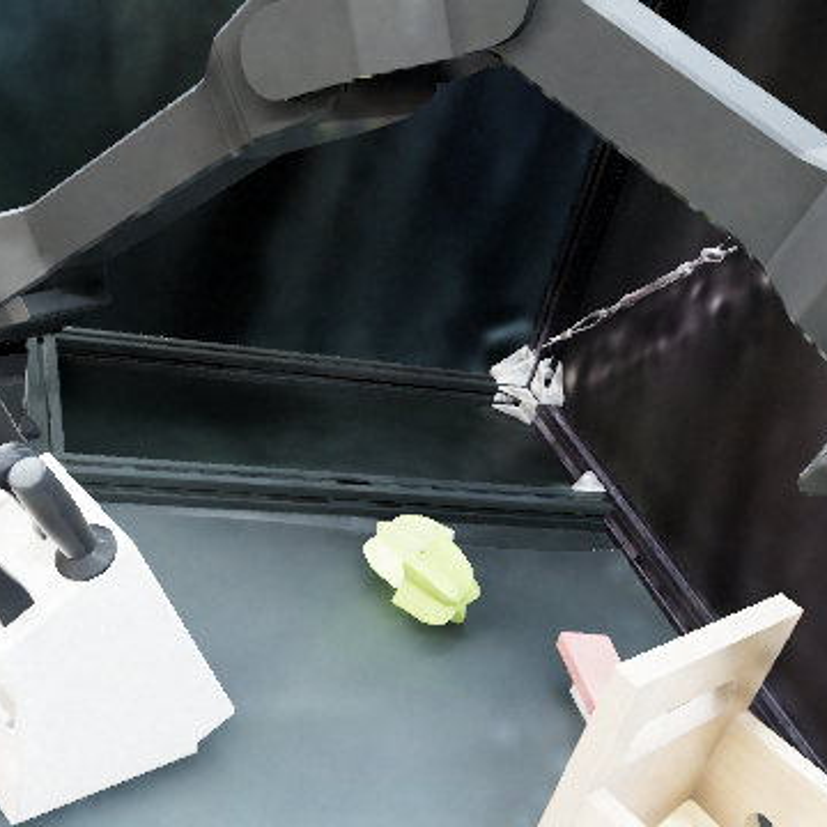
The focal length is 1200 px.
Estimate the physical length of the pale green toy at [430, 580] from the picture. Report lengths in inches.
~2.8 inches.
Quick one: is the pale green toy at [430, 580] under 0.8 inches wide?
No.
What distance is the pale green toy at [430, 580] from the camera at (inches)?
~25.7 inches.
